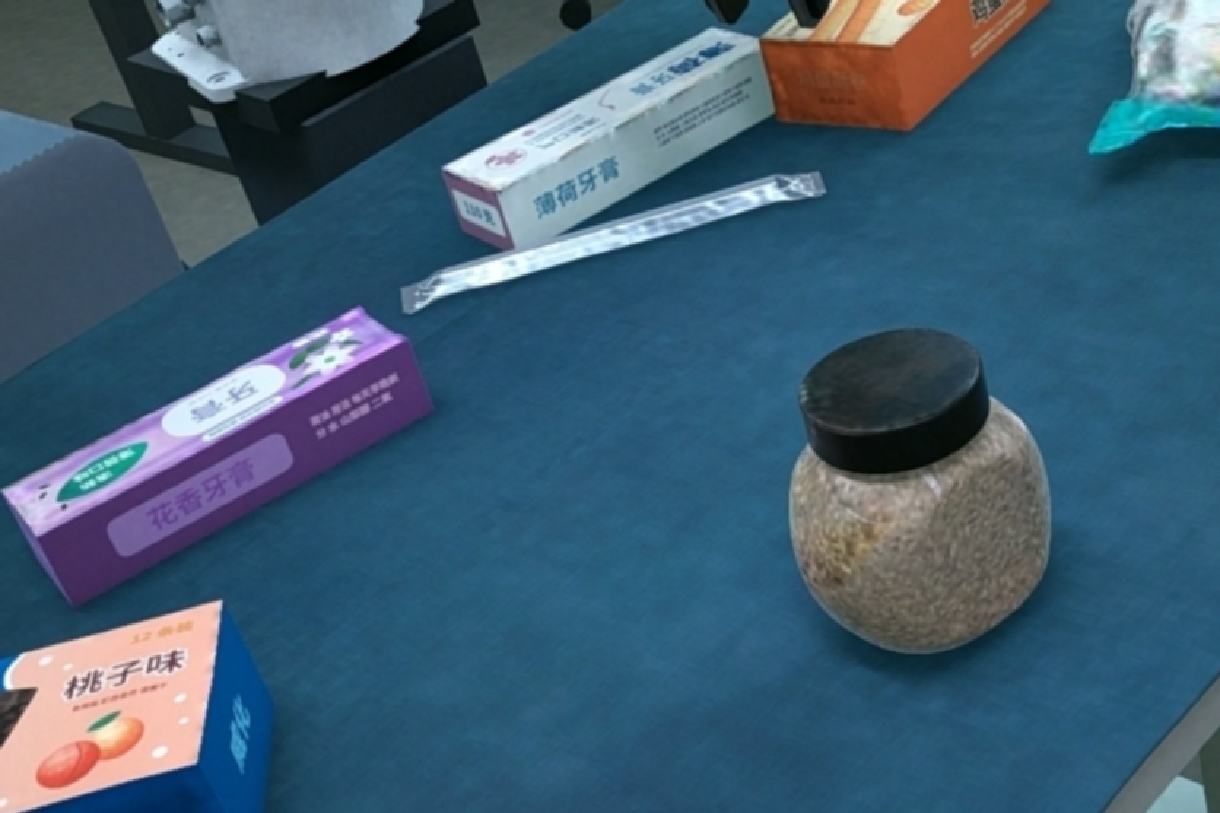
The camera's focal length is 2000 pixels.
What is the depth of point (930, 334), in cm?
71.0
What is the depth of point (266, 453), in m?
0.91
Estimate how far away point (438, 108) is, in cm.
137.6
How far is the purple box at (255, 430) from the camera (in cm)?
87.9
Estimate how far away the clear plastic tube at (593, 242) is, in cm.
105.3
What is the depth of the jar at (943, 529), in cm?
71.5
